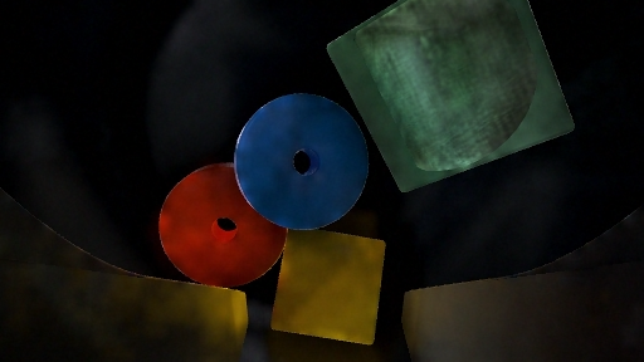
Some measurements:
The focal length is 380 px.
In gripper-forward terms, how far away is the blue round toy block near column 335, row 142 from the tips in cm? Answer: ~1.0 centimeters
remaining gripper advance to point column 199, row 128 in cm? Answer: ~2.2 centimeters
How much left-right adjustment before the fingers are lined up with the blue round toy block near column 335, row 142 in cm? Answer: right by 0.3 centimeters
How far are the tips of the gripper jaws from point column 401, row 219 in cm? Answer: ~3.6 centimeters
